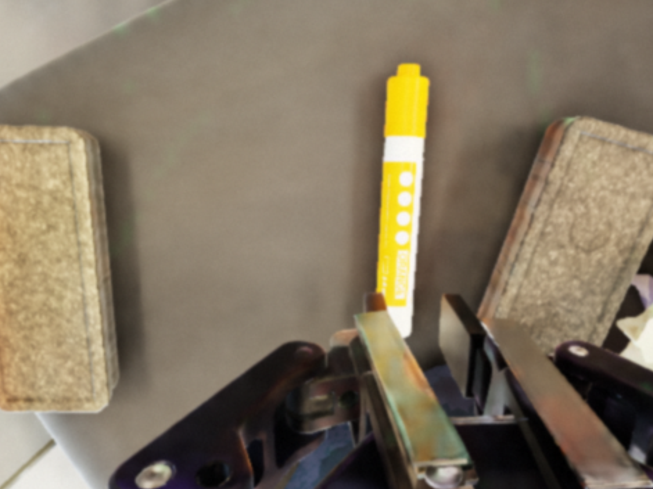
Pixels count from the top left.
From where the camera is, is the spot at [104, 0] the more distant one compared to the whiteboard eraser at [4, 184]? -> yes
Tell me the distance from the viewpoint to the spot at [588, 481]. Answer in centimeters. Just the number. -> 6.1
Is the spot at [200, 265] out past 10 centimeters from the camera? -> yes
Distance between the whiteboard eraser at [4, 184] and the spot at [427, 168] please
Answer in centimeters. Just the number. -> 18.0
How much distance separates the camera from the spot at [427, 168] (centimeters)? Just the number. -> 20.9
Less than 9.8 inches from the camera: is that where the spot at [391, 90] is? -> yes
